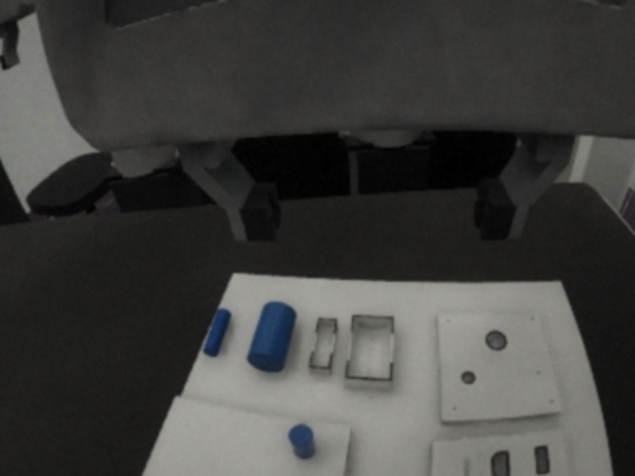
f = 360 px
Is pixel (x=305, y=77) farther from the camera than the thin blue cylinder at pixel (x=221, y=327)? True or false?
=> False.
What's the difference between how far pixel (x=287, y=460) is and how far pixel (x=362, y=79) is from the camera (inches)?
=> Just about 5.8 inches.
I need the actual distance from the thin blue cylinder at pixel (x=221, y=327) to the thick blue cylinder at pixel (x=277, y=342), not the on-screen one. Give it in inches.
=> Somewhere around 2.7 inches.
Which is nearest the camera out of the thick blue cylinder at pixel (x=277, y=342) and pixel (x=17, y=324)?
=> The thick blue cylinder at pixel (x=277, y=342) is closer to the camera.
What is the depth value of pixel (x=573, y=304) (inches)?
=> Roughly 12.8 inches.
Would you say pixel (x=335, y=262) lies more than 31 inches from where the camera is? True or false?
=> False.
